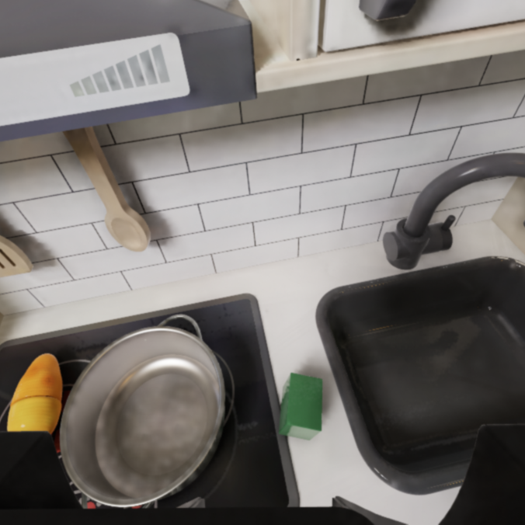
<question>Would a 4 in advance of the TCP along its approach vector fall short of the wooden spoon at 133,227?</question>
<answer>Yep</answer>
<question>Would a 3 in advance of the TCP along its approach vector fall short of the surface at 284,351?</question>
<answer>Yep</answer>
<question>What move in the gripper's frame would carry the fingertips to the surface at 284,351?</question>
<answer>Right: 0.8 in; down: 1.9 in; forward: 7.6 in</answer>
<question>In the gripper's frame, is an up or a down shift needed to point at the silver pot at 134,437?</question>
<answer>Down</answer>
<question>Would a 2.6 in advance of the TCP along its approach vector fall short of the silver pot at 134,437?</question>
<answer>Yep</answer>
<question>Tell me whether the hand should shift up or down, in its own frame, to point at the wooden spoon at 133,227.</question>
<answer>Up</answer>
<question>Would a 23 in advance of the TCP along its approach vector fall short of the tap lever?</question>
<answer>Nope</answer>
